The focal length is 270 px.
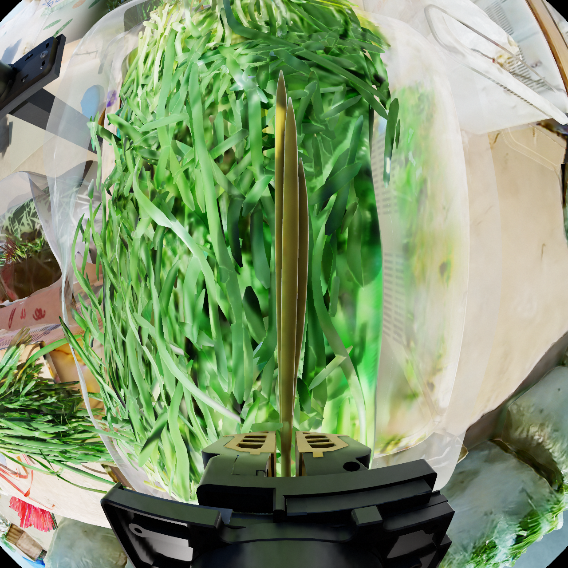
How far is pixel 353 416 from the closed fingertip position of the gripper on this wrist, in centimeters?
7.0

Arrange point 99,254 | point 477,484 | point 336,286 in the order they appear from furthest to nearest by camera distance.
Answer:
point 477,484 > point 99,254 > point 336,286

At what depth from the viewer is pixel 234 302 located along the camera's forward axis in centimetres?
14.6

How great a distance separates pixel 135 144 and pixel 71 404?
0.321 m

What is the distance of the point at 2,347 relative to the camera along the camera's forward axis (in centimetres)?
29.8

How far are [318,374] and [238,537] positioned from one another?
107 mm

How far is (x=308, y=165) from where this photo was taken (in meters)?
0.160

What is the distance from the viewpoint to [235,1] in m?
0.123

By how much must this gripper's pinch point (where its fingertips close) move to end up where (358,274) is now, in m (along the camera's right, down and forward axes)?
(0.047, -0.100, 0.027)

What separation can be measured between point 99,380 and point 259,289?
0.171 meters

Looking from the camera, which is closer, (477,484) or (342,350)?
(342,350)

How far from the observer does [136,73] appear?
0.172m

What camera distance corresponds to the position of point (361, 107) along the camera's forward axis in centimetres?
17.2

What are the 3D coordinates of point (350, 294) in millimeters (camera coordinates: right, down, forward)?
(42, 7, 166)

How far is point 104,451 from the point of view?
0.254 m

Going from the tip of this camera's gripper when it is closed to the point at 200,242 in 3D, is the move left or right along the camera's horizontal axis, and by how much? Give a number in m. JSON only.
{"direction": "left", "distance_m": 0.057}

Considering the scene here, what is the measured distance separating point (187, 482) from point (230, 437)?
3.18 inches

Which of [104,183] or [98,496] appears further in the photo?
[98,496]

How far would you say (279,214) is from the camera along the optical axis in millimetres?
132

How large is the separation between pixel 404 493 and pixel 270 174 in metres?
0.157

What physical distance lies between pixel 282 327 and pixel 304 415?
0.079 m

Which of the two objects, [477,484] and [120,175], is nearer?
[120,175]

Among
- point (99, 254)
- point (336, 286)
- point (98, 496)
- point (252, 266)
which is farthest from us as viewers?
point (98, 496)

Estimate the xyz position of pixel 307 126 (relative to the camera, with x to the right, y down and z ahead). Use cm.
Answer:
(1.6, -10.5, 15.6)

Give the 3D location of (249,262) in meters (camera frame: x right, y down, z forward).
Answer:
(-0.022, -0.013, 0.165)

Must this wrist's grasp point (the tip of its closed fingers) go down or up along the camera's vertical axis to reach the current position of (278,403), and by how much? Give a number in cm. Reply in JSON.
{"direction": "up", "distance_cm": 2.2}

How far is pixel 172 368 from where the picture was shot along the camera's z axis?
135 mm
